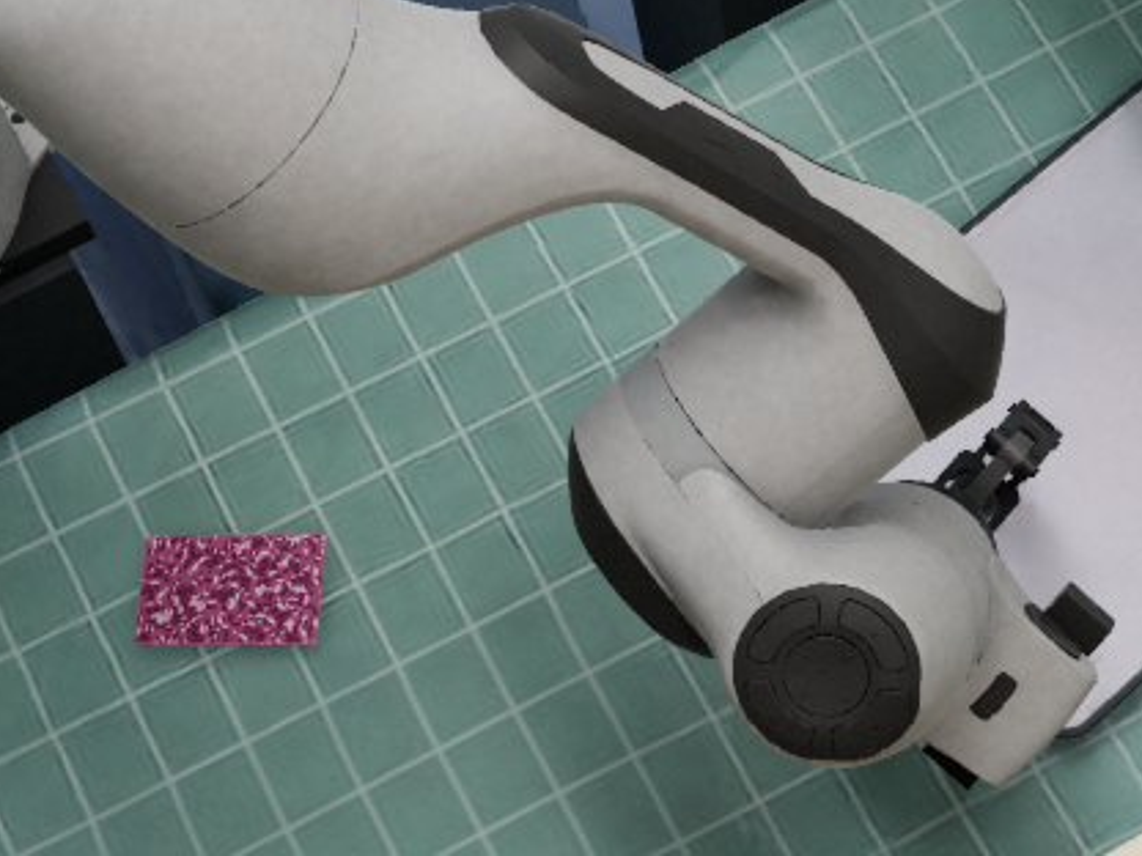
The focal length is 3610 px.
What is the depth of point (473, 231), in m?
1.244
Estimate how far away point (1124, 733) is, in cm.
162.6
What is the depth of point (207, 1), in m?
1.164
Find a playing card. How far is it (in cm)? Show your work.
Position in the image: (242, 583)
Endpoints: (140, 591), (320, 588)
Apparent size = sqrt((320 - 140)^2 + (591 - 588)^2) = 180 px
Physical size ≈ 8.6 cm
Depth = focal length * physical size / apparent size = 3610 * 8.6 / 180 = 172.5 cm
